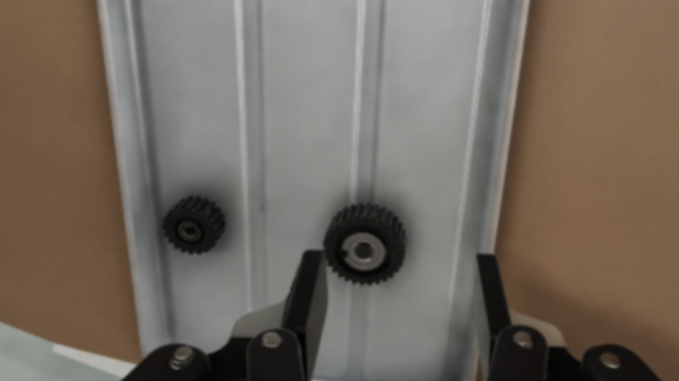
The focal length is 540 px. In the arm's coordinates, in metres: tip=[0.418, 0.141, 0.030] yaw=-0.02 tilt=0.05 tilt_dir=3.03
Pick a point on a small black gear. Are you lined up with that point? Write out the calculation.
Small black gear: pixel (202, 216)
Spot straight below the gripper: (407, 208)
Gap right in the picture: about -0.080 m
Gap up in the picture: about -0.001 m
Picture right, in the arm's axes = (cos(yaw), sin(yaw)) = (cos(-0.02), sin(-0.02)) = (1.000, -0.020)
Picture up, in the arm's axes = (-sin(yaw), cos(yaw)) = (0.020, 1.000)
Move = gap right * picture right + gap up * picture up = -0.080 * (1.000, -0.020) + (-0.001) * (0.020, 1.000) = (-0.080, 0.001) m
Goal = tip + move = (0.418, 0.141) + (-0.080, 0.001) = (0.338, 0.142) m
Distance to move = sqrt((-0.080)^2 + 0.001^2) = 0.080 m
Lined up (within 0.02 m)? 0.080 >= 0.02, so no
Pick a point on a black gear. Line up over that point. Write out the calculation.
Black gear: pixel (380, 266)
Spot straight below the gripper: (407, 208)
Gap right in the picture: about -0.012 m
Gap up in the picture: about -0.022 m
Picture right, in the arm's axes = (cos(yaw), sin(yaw)) = (cos(-0.02), sin(-0.02)) = (1.000, -0.020)
Picture up, in the arm's axes = (-sin(yaw), cos(yaw)) = (0.020, 1.000)
Move = gap right * picture right + gap up * picture up = -0.012 * (1.000, -0.020) + (-0.022) * (0.020, 1.000) = (-0.012, -0.022) m
Goal = tip + move = (0.418, 0.141) + (-0.012, -0.022) = (0.406, 0.119) m
Distance to move = sqrt((-0.012)^2 + (-0.022)^2) = 0.025 m
Lined up before moving (within 0.02 m)? 0.025 >= 0.02, so no
